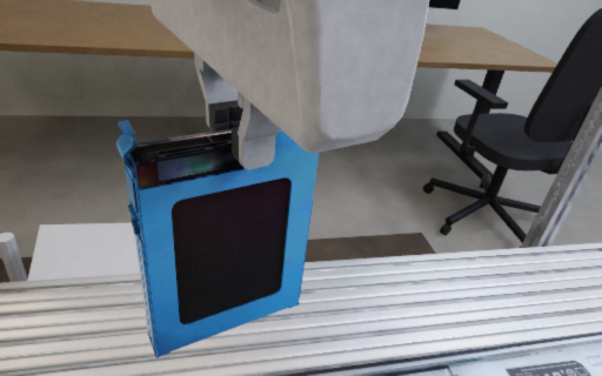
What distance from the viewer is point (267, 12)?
0.145 meters

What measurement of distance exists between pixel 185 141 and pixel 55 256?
617 mm

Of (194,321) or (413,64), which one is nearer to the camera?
(413,64)

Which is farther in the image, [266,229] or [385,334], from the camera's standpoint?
[385,334]

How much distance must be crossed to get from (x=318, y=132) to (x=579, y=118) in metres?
1.975

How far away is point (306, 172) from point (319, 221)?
6.108 ft

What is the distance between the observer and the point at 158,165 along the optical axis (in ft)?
0.698

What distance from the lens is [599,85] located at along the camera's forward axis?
1655 millimetres

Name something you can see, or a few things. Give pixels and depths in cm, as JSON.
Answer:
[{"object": "disk", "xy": [214, 216], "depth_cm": 24.9}]

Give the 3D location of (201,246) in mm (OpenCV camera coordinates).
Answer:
(-57, 34, 256)

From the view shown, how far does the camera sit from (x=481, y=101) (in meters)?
1.792

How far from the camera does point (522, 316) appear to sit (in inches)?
24.72

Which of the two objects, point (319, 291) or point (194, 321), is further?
point (319, 291)

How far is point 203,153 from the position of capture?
0.222 meters

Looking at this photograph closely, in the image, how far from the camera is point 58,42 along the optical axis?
164.4 centimetres

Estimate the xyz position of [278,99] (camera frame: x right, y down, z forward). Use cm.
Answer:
(-0.8, -3.0, 15.0)

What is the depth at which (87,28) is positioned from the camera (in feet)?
6.007

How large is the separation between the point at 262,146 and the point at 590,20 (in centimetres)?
165.0
